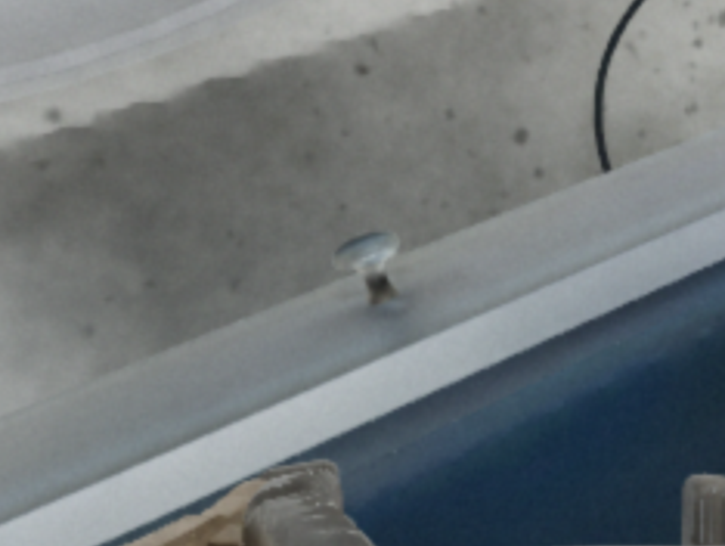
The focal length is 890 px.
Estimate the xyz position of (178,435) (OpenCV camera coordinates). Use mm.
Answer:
(-56, 50, 287)

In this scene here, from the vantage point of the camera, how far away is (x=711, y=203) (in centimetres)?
32.6

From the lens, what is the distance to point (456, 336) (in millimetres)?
295

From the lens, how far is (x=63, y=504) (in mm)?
273

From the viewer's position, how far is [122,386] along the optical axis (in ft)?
1.246

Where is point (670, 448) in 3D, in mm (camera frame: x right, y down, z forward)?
(162, 92, 451)

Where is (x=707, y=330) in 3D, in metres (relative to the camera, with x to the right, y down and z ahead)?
(0.182, 0.031, 0.449)

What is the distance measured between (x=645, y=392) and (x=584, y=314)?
0.528 ft

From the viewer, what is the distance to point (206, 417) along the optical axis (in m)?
0.296

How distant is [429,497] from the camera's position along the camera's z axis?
42.0 cm

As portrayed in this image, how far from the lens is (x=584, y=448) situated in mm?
438

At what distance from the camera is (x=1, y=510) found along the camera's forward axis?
0.918 feet

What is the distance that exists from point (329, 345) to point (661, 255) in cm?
12.4

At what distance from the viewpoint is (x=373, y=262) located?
34.9cm
